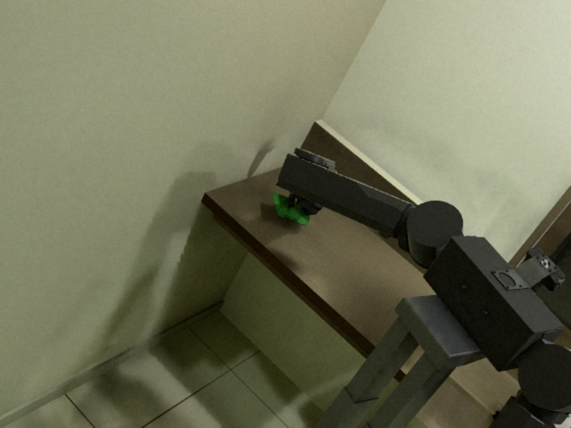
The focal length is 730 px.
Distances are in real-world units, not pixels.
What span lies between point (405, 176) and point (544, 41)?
59.3 cm

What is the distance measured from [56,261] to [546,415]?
1178mm

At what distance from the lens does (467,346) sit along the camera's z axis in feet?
4.735

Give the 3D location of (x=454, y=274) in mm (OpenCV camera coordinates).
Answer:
(346, 123, 1504)

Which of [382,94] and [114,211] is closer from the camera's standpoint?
[114,211]

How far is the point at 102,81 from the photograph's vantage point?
1.499m

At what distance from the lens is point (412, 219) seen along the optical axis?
5.256 ft

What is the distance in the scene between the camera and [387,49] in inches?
90.82

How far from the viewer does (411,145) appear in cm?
233.9

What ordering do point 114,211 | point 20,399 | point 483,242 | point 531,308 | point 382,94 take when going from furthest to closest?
point 382,94, point 20,399, point 114,211, point 483,242, point 531,308

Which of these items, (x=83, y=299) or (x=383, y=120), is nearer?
(x=83, y=299)

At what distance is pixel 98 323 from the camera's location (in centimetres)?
224.2

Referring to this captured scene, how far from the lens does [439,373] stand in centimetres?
145.5

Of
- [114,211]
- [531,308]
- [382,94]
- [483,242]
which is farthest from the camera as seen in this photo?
[382,94]

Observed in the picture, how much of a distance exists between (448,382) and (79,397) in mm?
1176

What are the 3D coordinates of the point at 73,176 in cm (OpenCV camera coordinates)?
(-47.4, -8.3, 164.3)

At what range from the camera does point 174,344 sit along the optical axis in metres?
2.750

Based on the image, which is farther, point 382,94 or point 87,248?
point 382,94

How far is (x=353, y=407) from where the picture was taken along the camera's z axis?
1.618m

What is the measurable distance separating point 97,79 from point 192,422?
142.2cm

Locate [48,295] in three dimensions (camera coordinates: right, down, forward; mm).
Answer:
(-614, 212, 1905)

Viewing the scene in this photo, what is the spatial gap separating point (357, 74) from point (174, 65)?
2.915 feet

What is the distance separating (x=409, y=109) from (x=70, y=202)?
111.9cm
